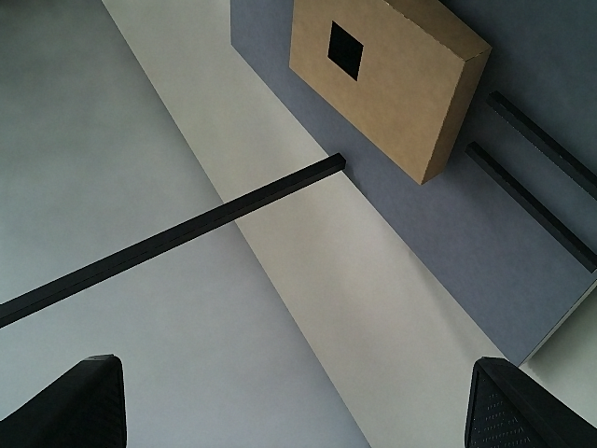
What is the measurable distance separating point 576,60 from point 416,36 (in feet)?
0.20

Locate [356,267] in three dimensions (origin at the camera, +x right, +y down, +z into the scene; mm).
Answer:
(43, 32, 452)

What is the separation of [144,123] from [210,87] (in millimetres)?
170

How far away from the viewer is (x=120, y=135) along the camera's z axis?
2.252 ft

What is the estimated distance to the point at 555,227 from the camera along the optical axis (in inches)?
9.65

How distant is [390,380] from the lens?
0.49 meters

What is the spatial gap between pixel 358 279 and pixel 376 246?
5.3 cm

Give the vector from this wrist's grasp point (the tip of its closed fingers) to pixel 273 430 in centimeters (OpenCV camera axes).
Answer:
(-2.3, 16.2, 46.1)

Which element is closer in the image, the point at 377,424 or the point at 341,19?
the point at 341,19

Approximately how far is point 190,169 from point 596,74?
0.53m

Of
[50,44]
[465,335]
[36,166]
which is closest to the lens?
[465,335]

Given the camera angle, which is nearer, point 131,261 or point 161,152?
point 131,261

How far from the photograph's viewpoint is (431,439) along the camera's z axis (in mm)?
466

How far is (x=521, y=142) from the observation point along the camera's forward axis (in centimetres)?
24.7

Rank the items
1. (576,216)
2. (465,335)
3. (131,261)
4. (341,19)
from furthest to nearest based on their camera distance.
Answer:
(465,335) → (131,261) → (341,19) → (576,216)

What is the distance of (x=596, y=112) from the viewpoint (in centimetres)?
21.2

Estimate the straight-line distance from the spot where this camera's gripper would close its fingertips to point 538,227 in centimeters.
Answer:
17.3

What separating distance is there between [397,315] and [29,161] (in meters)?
0.44

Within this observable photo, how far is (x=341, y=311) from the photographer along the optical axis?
51.3 centimetres

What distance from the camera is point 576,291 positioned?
0.26 metres

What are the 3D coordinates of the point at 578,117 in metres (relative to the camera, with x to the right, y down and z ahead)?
(0.100, -0.038, 0.219)

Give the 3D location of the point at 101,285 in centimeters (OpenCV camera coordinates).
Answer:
(-19.7, 6.1, 61.1)

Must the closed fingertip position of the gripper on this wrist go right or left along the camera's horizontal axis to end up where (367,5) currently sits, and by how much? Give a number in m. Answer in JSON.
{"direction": "right", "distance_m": 0.029}

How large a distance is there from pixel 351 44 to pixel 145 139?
1.439 ft

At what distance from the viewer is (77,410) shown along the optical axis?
0.10 meters

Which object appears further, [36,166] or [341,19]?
[36,166]

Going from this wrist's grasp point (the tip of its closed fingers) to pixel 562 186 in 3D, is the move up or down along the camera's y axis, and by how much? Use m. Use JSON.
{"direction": "up", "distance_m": 0.050}
